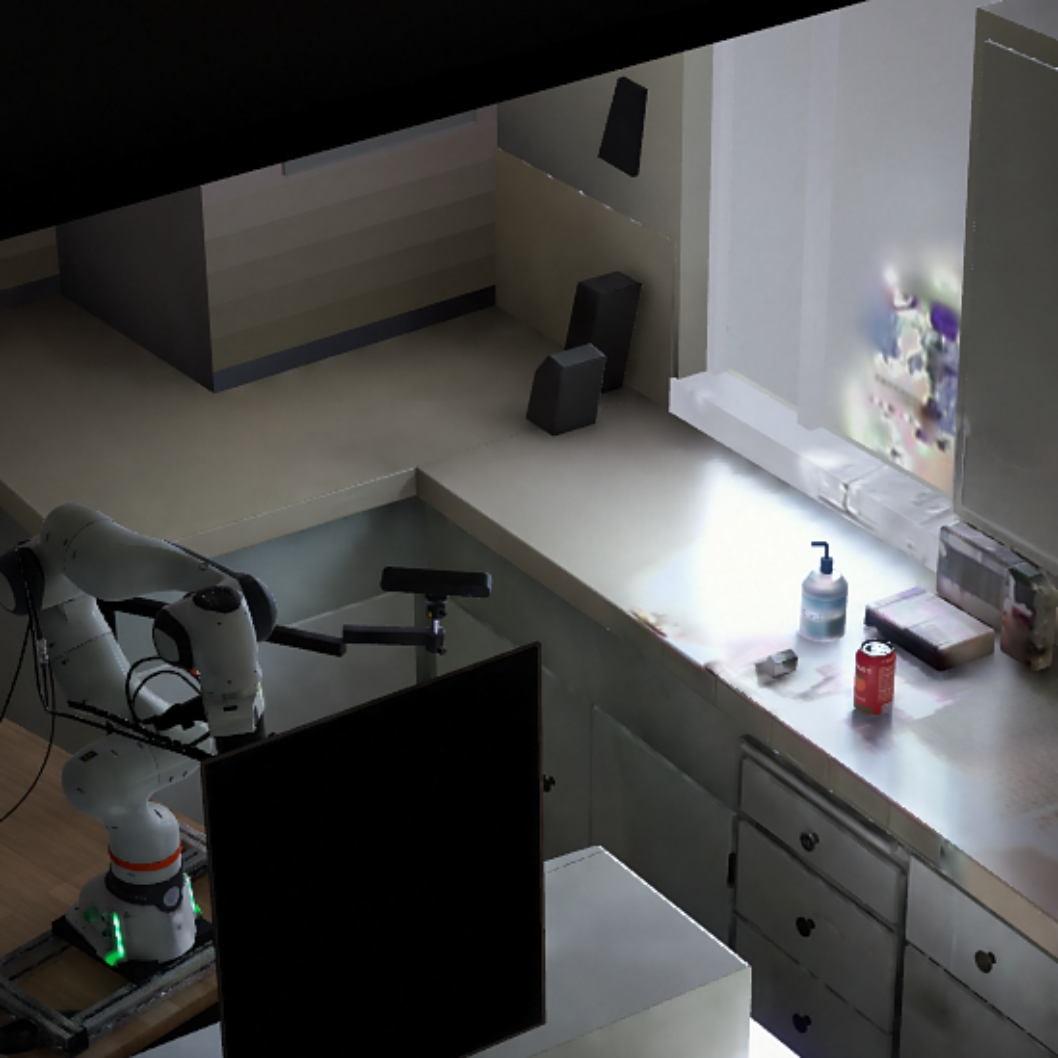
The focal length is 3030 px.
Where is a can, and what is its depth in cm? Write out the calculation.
Position in the image: (879, 661)
Edges: (874, 639), (874, 714)
Size in the image = 714 - 639 = 75 px
True size ~ 12.5 cm
Distance from the camera = focal length * true size / size in the image = 3030 * 12.5 / 75 = 505.0 cm
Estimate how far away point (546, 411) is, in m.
5.99
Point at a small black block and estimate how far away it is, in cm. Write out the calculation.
Position in the image: (563, 384)
Edges: (558, 435), (571, 349)
Size in the image = sqrt((571 - 558)**2 + (435 - 349)**2) = 87 px
True size ~ 17.7 cm
Distance from the camera = focal length * true size / size in the image = 3030 * 17.7 / 87 = 616.4 cm
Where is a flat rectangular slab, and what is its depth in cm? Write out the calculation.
Position in the image: (927, 633)
Edges: (879, 599), (980, 658)
Size in the image = sqrt((980 - 879)**2 + (658 - 599)**2) = 117 px
True size ~ 21.2 cm
Distance from the camera = focal length * true size / size in the image = 3030 * 21.2 / 117 = 549.0 cm
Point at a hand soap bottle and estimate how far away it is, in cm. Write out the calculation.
Position in the image: (816, 621)
Edges: (823, 542), (823, 641)
Size in the image = 641 - 542 = 99 px
True size ~ 17.9 cm
Distance from the camera = focal length * true size / size in the image = 3030 * 17.9 / 99 = 547.8 cm
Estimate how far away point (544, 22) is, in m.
3.31
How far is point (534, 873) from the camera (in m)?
3.77
